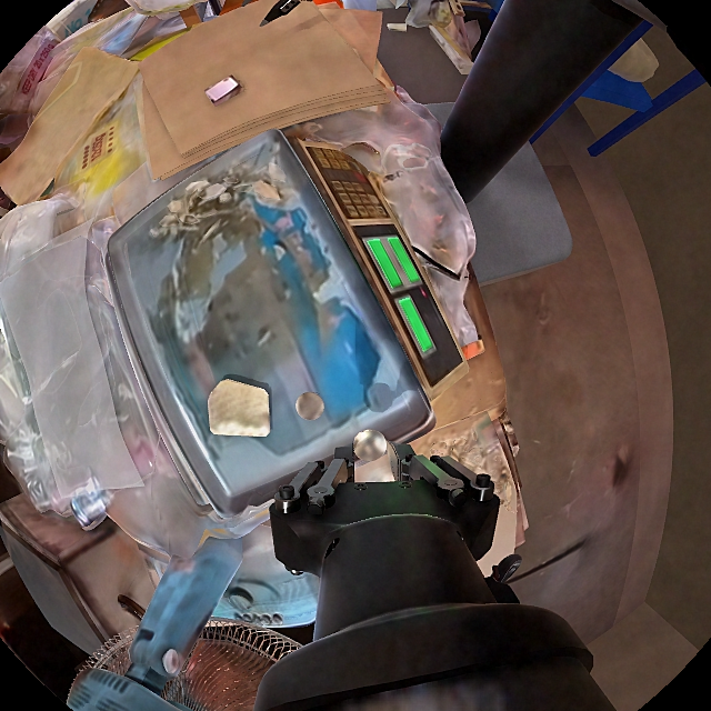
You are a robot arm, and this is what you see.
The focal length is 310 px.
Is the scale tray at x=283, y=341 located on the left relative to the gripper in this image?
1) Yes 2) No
1) Yes

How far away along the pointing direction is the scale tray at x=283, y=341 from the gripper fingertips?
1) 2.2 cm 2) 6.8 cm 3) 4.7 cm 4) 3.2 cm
3) 4.7 cm

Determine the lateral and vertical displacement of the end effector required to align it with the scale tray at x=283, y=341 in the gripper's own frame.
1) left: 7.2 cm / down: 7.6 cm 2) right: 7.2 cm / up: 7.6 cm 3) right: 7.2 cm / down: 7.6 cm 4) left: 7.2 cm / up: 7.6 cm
4) left: 7.2 cm / up: 7.6 cm

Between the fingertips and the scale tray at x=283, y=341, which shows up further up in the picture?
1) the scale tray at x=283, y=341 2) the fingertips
1) the scale tray at x=283, y=341

